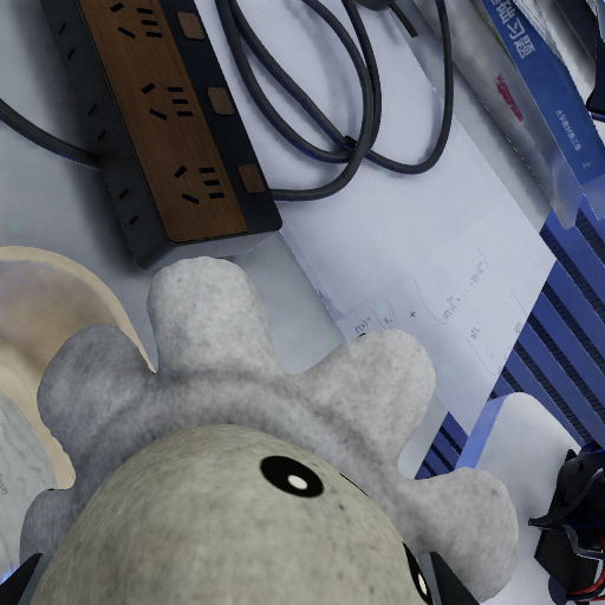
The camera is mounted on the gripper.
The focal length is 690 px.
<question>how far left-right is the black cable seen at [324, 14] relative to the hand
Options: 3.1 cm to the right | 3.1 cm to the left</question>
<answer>3.1 cm to the right</answer>
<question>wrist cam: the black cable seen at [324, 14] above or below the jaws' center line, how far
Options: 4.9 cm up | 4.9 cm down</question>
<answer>4.9 cm up</answer>
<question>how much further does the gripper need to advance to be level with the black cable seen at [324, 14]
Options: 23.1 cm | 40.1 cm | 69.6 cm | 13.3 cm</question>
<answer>40.1 cm</answer>
